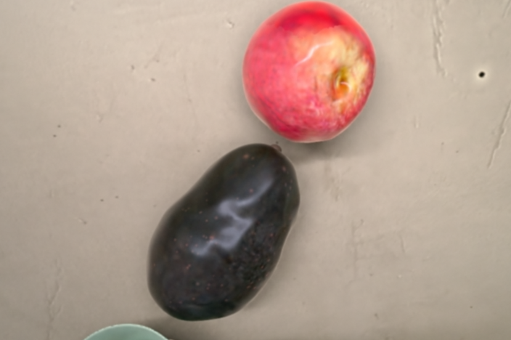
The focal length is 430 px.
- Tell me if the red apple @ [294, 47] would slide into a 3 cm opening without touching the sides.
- No
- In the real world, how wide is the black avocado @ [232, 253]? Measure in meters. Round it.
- Just about 0.05 m.
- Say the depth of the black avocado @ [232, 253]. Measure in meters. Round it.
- Approximately 0.18 m.
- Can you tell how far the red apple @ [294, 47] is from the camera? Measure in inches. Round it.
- The camera is 6 in from the red apple @ [294, 47].
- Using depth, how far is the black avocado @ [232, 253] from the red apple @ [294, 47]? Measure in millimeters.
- Approximately 84 mm.
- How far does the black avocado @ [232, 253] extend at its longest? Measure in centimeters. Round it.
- It's about 8 cm long.
